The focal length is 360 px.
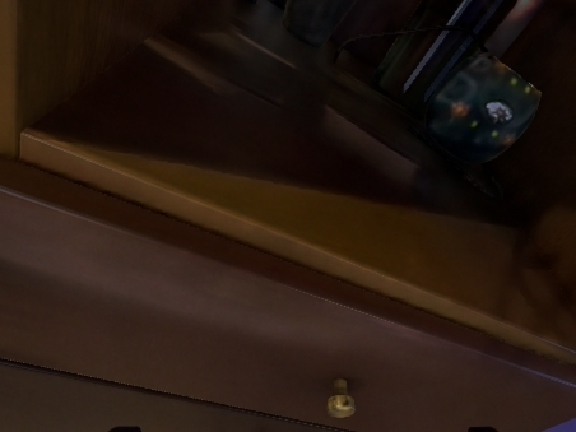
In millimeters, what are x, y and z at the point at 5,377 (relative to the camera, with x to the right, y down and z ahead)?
(-153, 90, 216)

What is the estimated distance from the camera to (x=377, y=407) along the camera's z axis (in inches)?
8.81

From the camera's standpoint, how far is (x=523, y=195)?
1.102 ft

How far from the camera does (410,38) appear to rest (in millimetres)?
385

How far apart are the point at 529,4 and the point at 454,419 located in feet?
1.554

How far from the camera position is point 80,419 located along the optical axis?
0.250 m

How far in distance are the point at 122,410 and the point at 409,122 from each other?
0.354 m

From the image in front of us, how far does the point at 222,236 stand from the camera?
161 mm

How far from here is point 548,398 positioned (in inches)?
8.18

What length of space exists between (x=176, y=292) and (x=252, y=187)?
0.057 m

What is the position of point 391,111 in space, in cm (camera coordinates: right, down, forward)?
(11.1, -11.0, 37.9)

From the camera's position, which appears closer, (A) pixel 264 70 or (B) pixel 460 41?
(A) pixel 264 70

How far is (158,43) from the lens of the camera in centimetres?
23.3

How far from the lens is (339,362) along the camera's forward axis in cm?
19.1

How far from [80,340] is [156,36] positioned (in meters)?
0.179

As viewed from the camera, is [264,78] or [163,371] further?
[264,78]

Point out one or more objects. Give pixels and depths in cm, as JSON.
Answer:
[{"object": "rounded container", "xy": [479, 115], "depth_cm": 33.1}]
